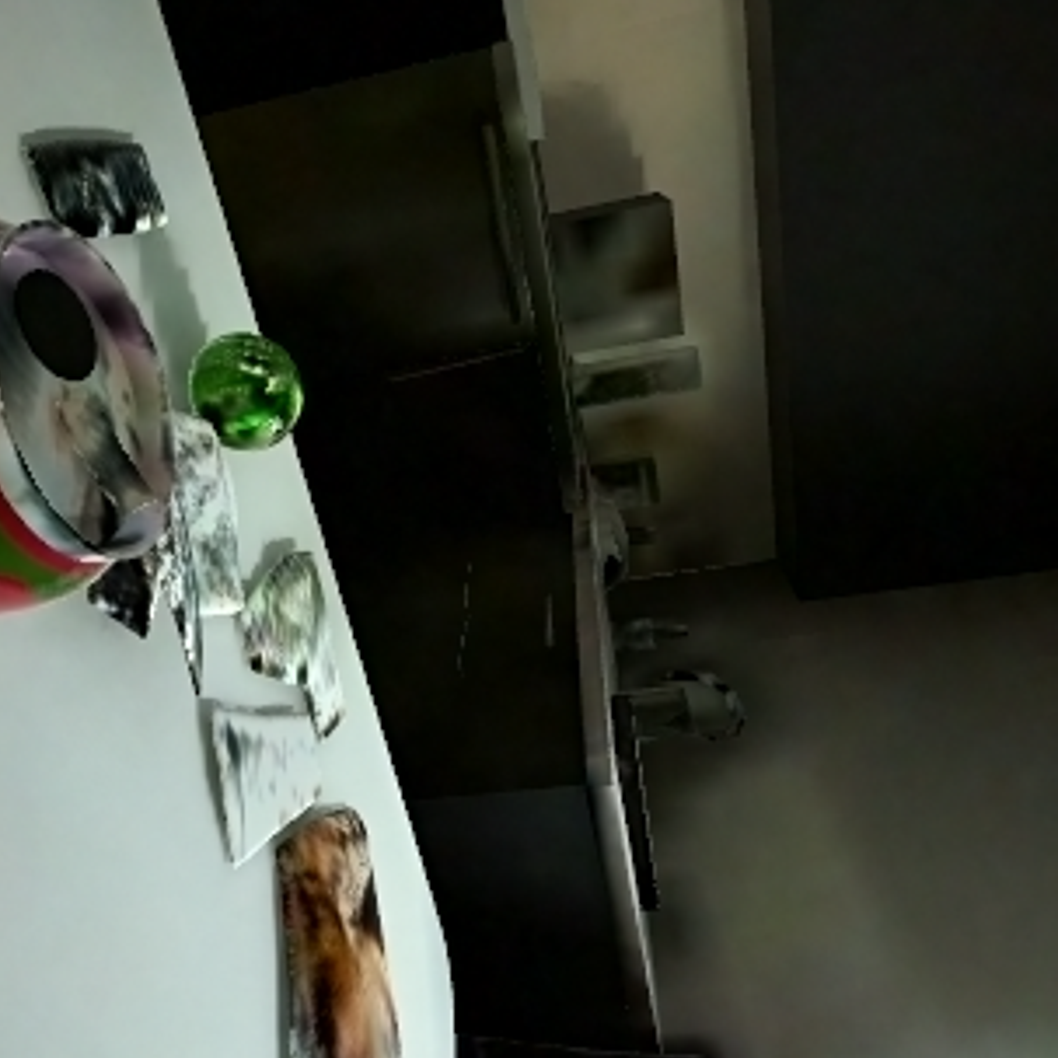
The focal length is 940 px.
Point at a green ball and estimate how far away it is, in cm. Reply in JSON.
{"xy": [228, 385], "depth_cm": 47.0}
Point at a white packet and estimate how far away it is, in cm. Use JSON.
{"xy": [284, 787], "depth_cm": 52.2}
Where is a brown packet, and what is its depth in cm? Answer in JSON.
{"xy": [319, 937], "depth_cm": 50.9}
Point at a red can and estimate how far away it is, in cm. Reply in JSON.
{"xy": [19, 403], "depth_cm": 14.1}
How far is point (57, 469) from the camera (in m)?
0.15
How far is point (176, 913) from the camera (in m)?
0.40
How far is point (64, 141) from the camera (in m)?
0.39
